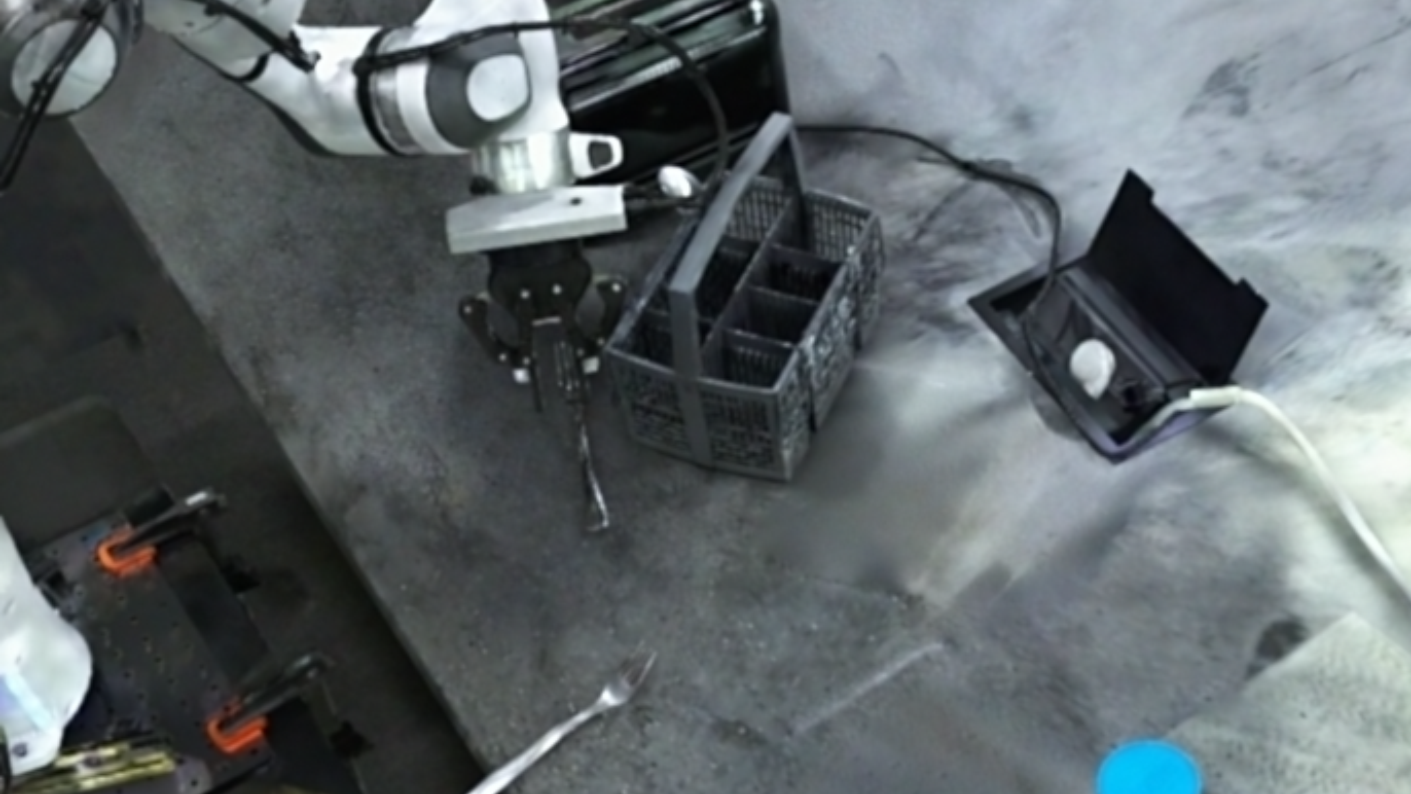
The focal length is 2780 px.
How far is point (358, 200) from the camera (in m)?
2.487
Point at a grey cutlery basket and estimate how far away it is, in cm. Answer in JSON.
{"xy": [809, 309], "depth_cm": 225.5}
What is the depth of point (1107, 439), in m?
2.297
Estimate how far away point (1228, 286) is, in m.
2.313
